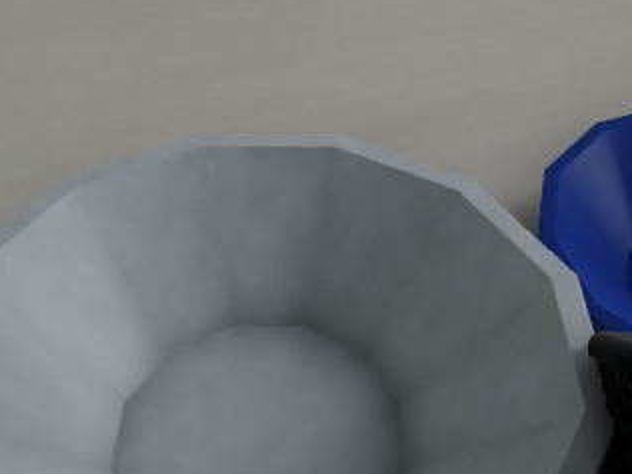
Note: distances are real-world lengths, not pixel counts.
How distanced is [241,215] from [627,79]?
5.04 inches

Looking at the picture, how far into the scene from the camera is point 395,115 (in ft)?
0.632

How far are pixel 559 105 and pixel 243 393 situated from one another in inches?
4.89

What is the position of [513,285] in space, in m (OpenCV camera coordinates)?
(0.018, 0.004, 0.084)

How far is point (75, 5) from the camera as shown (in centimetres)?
23.3

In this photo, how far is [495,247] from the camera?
0.283 ft

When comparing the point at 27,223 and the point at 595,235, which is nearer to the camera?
the point at 27,223

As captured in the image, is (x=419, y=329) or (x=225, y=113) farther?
(x=225, y=113)

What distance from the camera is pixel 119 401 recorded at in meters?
0.089

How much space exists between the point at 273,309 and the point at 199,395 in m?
0.012

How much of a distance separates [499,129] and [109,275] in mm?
115

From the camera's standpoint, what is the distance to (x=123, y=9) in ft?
0.754

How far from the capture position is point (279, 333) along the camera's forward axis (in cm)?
9.6

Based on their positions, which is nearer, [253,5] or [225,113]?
[225,113]

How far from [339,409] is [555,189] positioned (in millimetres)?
73

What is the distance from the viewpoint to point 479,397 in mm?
81

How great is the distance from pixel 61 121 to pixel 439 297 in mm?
135

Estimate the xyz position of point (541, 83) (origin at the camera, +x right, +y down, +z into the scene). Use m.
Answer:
(0.049, -0.034, 0.196)

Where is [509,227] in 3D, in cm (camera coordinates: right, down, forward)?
(1.9, -0.1, 8.7)

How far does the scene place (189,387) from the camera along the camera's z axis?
0.091 meters

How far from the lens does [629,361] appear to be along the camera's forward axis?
0.219 feet

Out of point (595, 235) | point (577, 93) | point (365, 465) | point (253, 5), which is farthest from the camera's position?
point (253, 5)

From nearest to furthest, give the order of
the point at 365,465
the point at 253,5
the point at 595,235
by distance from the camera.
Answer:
the point at 365,465 < the point at 595,235 < the point at 253,5
